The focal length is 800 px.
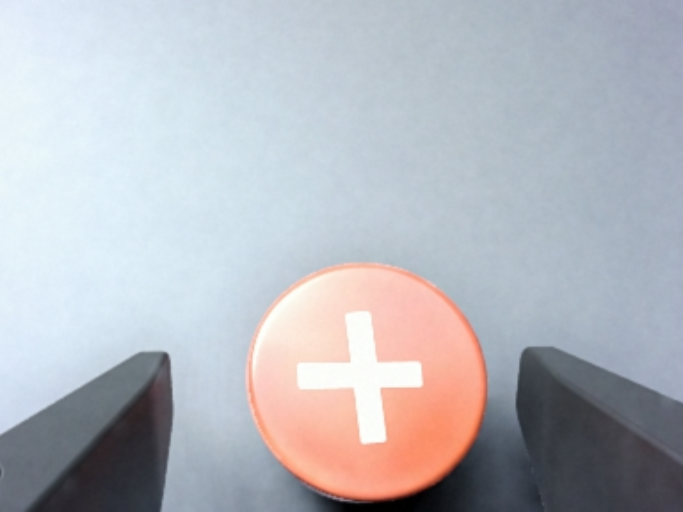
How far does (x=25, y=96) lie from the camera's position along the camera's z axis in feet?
0.459

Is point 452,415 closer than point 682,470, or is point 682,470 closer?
point 682,470

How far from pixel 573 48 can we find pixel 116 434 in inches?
4.32

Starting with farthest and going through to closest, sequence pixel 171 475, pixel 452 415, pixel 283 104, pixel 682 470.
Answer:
pixel 283 104 → pixel 171 475 → pixel 452 415 → pixel 682 470

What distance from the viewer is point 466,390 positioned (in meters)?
0.095

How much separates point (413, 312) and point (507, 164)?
0.053 meters

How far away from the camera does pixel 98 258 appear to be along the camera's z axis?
0.131 meters

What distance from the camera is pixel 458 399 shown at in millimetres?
95

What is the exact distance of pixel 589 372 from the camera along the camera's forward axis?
0.321 ft

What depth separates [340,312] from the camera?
9.7 centimetres

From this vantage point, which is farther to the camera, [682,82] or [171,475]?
[682,82]

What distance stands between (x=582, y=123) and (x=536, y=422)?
0.205 ft

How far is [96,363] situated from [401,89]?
0.232ft

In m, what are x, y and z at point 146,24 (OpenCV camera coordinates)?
(-0.036, -0.043, 0.146)

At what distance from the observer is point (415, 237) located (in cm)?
13.6

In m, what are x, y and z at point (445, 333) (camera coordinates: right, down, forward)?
(0.013, 0.009, 0.097)

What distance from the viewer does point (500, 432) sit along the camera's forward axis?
12.6 cm
